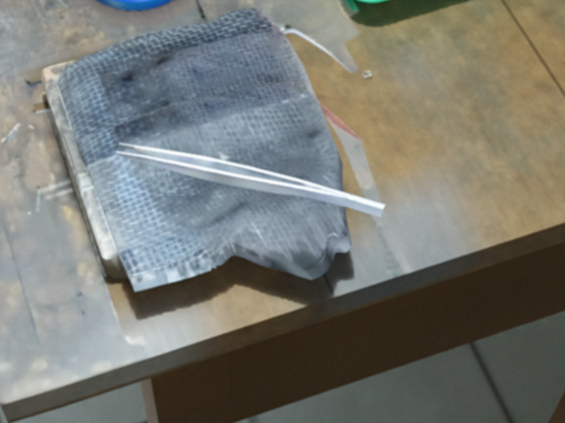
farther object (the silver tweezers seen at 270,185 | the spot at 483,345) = spot at 483,345
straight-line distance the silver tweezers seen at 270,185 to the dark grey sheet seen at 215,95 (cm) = 7.4
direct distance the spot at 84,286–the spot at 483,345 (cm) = 101.6
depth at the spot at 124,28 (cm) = 77.2
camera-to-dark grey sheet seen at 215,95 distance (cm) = 68.6
